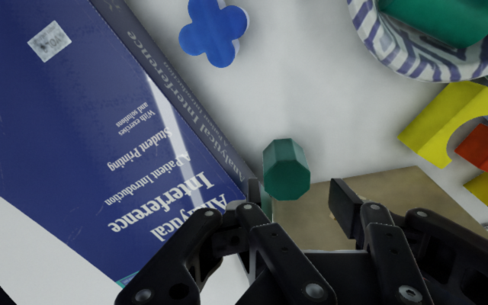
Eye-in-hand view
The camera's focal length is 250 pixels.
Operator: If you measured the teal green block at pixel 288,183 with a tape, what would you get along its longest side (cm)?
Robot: About 5.4 centimetres
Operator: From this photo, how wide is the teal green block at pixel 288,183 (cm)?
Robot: About 3.6 centimetres
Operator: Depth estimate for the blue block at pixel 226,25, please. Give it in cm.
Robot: About 14.5 centimetres
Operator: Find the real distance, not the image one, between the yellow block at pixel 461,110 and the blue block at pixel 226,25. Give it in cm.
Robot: About 17.2 centimetres
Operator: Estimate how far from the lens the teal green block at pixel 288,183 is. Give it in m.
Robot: About 0.198 metres
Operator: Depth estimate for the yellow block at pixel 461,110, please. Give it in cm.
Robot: About 17.4 centimetres
